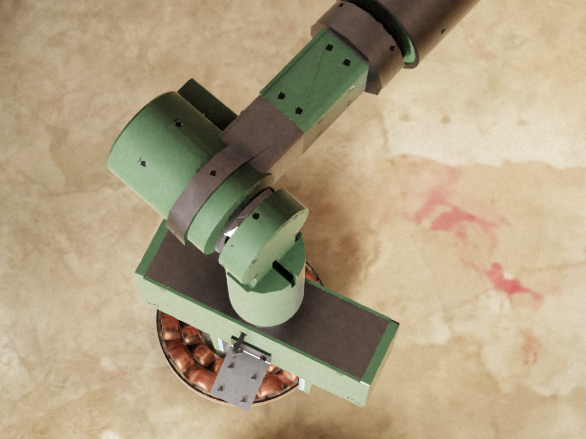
### Report the depth value at point (201, 139). Use cm.
85.4 centimeters

### Check whether the distance from the camera to point (352, 333) is below 200 centimeters. Write 1 for yes and 0 for no.
1

### How far is point (394, 39) from where the picture was taken? Use cm.
89.0 centimeters

### What's the range from the camera to point (200, 164)? Use cm.
84.8 centimeters

### From the camera, how far is point (228, 301)? Use cm.
99.2 centimeters

### Point (219, 355) or point (414, 11): which one is nearer the camera?
point (414, 11)

